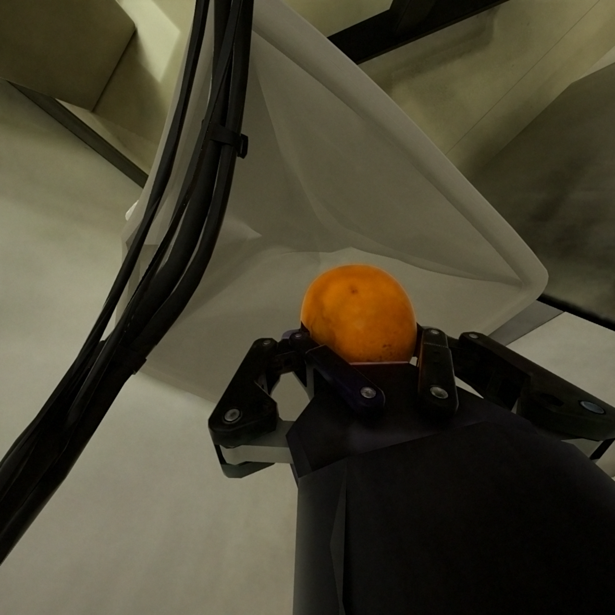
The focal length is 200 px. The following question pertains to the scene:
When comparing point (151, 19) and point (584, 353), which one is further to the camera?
point (151, 19)

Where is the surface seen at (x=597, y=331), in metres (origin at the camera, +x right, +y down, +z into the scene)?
(0.344, 0.028, 0.233)

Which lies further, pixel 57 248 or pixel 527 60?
pixel 527 60

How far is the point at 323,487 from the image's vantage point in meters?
0.047

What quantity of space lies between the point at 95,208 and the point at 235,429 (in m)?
0.685

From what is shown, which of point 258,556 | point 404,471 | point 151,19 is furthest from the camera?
point 151,19

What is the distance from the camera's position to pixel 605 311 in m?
0.238

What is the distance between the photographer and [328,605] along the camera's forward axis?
0.108 feet

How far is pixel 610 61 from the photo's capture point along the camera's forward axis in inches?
19.92

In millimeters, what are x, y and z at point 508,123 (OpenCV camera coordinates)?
(694, -636, 679)

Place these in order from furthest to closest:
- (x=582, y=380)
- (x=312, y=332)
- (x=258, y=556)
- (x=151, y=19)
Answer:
(x=151, y=19) → (x=258, y=556) → (x=582, y=380) → (x=312, y=332)

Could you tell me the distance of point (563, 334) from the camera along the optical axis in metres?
0.254

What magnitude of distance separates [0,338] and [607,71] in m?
1.292

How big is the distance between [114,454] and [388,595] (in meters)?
0.340

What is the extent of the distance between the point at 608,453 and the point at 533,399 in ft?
0.802

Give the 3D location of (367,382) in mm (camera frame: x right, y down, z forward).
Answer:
(23, 29, 76)

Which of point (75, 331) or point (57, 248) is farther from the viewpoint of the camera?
point (57, 248)

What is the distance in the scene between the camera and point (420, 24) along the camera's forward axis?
52.1cm

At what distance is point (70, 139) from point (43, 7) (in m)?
0.249

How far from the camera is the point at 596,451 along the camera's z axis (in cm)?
7.1

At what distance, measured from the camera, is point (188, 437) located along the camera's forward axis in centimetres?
29.1

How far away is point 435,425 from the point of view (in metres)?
0.067

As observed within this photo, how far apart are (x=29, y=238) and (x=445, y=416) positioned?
58.6 centimetres
